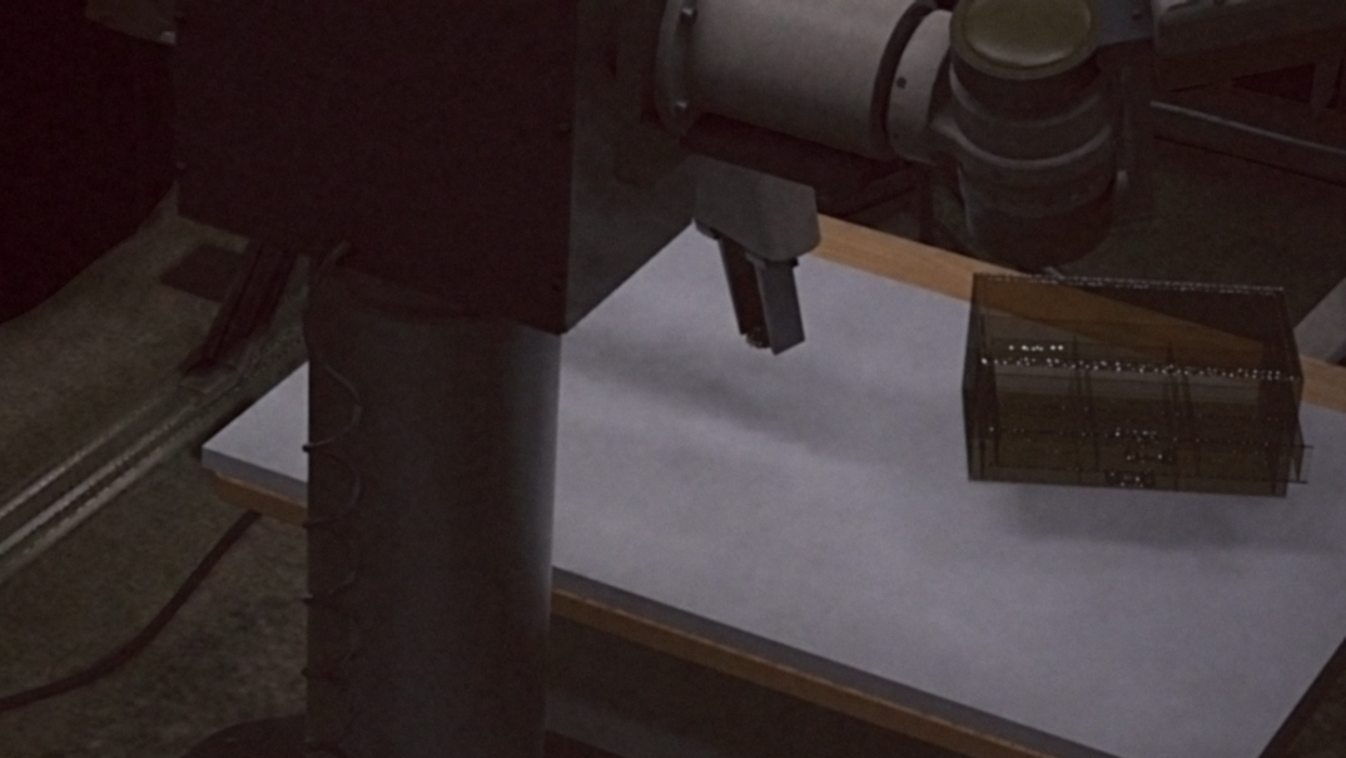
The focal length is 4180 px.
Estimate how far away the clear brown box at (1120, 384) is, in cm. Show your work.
Actual size ~ 24.8 cm
Endpoints: (961, 376), (1301, 394)
Size in the image = sqrt((1301 - 961)**2 + (394 - 376)**2) = 340 px
Distance = focal length * actual size / size in the image = 4180 * 24.8 / 340 = 304.9 cm
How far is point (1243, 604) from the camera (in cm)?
291.5
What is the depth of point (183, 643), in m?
3.856
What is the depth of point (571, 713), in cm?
337.8
